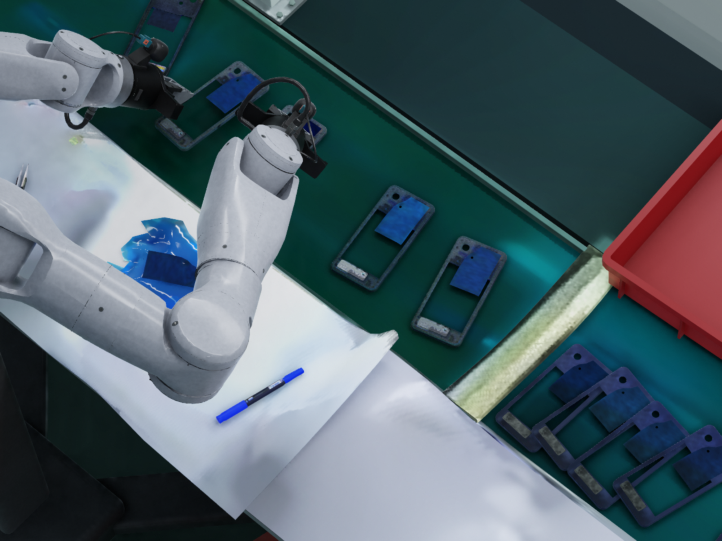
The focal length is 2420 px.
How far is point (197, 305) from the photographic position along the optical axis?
289.0 cm

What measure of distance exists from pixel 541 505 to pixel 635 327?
312mm

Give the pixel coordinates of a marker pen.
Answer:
(266,391)

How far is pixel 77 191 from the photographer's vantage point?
3.49 metres

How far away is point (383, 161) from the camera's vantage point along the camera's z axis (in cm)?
352.2

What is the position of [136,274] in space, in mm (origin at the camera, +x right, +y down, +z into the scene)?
(-316, 5, 3403)

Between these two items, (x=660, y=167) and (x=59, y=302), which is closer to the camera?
(x=59, y=302)

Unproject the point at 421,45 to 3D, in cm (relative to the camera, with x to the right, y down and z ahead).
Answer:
(8.9, -33.4, 360.0)

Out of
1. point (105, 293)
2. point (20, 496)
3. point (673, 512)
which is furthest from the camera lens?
point (20, 496)

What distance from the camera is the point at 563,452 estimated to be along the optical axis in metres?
3.27

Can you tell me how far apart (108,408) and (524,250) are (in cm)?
101.1

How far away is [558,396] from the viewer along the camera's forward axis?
3.32 meters

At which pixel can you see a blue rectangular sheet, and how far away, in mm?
[480,269], 3420 mm

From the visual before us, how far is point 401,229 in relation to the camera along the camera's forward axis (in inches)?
136.05

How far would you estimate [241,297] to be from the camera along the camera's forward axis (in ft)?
9.66

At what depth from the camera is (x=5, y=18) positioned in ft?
12.04

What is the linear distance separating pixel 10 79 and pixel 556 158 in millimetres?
792

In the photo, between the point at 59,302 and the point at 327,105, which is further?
the point at 327,105

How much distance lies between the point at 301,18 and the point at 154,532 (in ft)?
3.10
